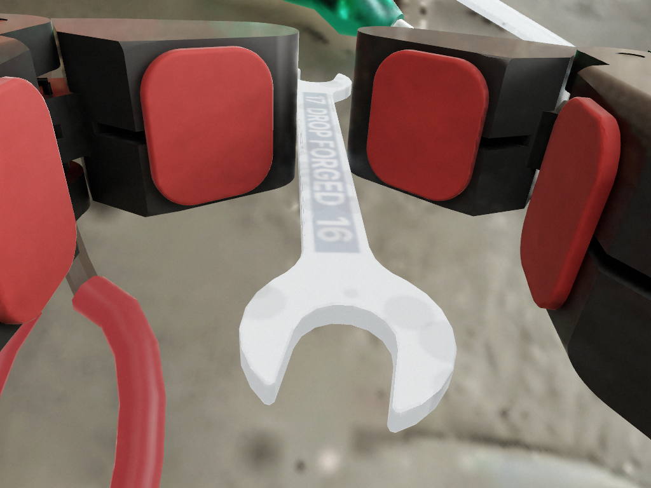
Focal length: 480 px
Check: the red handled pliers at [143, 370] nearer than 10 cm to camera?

no

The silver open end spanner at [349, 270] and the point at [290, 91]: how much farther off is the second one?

2.6 cm

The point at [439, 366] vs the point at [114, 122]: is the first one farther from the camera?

no

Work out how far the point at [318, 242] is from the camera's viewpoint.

9.9 cm

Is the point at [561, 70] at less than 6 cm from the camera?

no

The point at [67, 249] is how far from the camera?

8.6 cm

